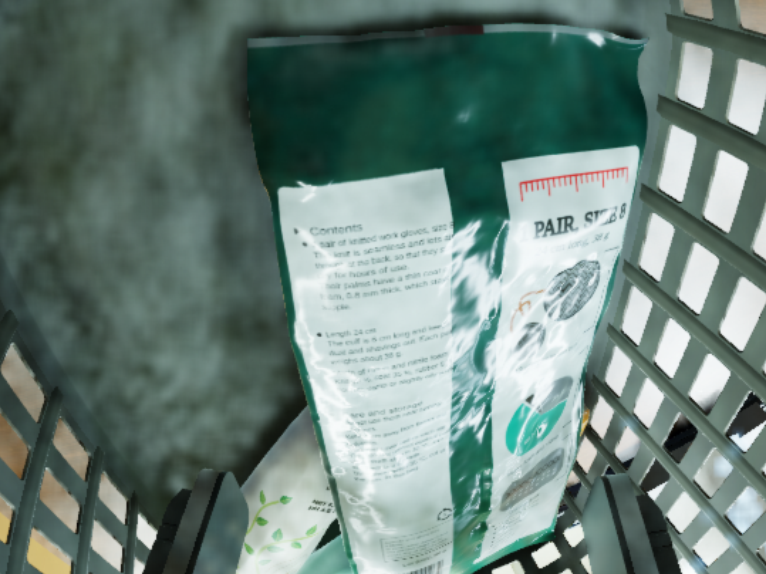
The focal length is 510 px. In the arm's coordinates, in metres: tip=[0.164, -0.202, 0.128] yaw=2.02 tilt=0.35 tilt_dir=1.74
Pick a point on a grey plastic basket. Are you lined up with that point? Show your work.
Grey plastic basket: pixel (78, 155)
Spot straight below the gripper: (361, 341)
Error right in the image ≈ -0.076 m
Error up in the image ≈ 0.066 m
Image right, in the arm's axes = (cos(yaw), sin(yaw)) = (cos(2.02), sin(2.02)) = (-0.434, 0.901)
Image up, in the arm's axes = (-sin(yaw), cos(yaw)) = (-0.901, -0.434)
Move = error right × image right + error up × image up = -0.076 × (-0.434, 0.901) + 0.066 × (-0.901, -0.434) = (-0.026, -0.097) m
Goal = tip + move = (0.164, -0.202) + (-0.026, -0.097) = (0.138, -0.299) m
Length of the move = √((-0.026)² + (-0.097)²) = 0.100 m
Lined up (within 0.02 m)? 0.100 ≥ 0.02, so no
